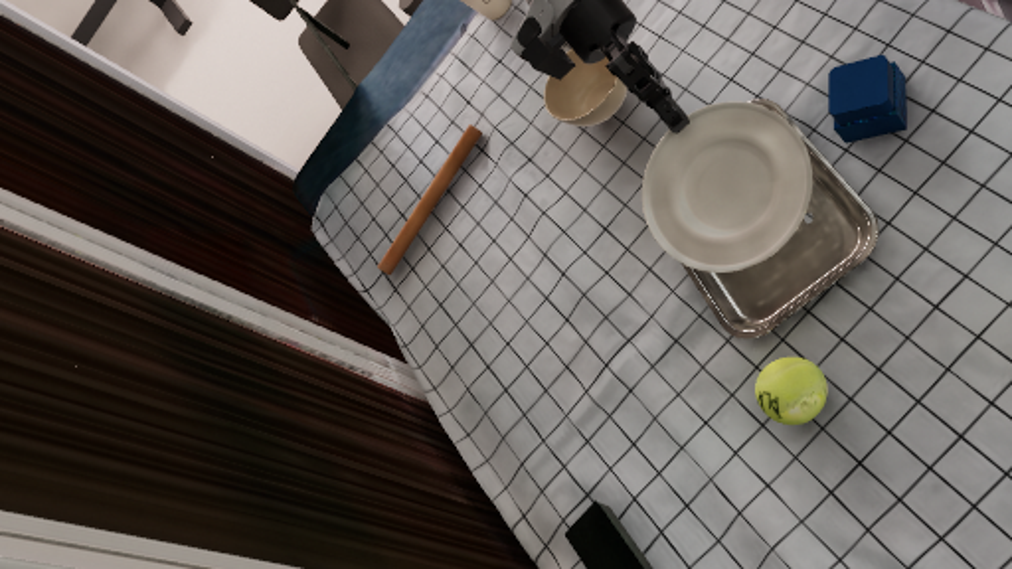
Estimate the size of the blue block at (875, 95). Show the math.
Actual span ≈ 8.2 cm
Opposite edges: (828, 107), (905, 89)
Span in the image = √((905 - 828)² + (107 - 89)²) = 79 px
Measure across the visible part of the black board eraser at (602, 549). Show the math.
Actual span ≈ 5.7 cm
Opposite edges: (583, 563), (627, 531)
Span in the image = √((627 - 583)² + (563 - 531)²) = 54 px
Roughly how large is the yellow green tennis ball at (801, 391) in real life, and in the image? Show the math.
Actual span ≈ 6.6 cm
Opposite edges: (755, 391), (828, 391)
Span in the image = 828 - 755 = 73 px
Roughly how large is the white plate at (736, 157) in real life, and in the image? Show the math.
Actual span ≈ 18.2 cm
Opposite edges: (664, 249), (790, 123)
Span in the image = √((790 - 664)² + (249 - 123)²) = 178 px
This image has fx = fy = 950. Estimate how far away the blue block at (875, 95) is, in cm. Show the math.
Depth = focal length × actual span / span in the image = 950 × 8.2 / 79 = 98.6 cm
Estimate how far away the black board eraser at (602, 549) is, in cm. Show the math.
Depth = focal length × actual span / span in the image = 950 × 5.7 / 54 = 100.3 cm
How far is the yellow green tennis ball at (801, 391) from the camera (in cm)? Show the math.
Depth = focal length × actual span / span in the image = 950 × 6.6 / 73 = 85.9 cm
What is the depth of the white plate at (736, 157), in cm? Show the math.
Depth = focal length × actual span / span in the image = 950 × 18.2 / 178 = 97.1 cm
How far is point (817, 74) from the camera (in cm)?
105.3
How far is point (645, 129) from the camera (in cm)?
118.9
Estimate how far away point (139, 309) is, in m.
1.041
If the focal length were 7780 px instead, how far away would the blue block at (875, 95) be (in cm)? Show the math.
Depth = focal length × actual span / span in the image = 7780 × 8.2 / 79 = 807.5 cm
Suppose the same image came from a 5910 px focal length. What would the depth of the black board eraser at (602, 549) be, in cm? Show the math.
Depth = focal length × actual span / span in the image = 5910 × 5.7 / 54 = 623.8 cm
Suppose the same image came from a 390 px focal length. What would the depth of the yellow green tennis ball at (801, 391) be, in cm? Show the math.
Depth = focal length × actual span / span in the image = 390 × 6.6 / 73 = 35.3 cm
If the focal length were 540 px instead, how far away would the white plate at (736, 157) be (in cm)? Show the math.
Depth = focal length × actual span / span in the image = 540 × 18.2 / 178 = 55.2 cm
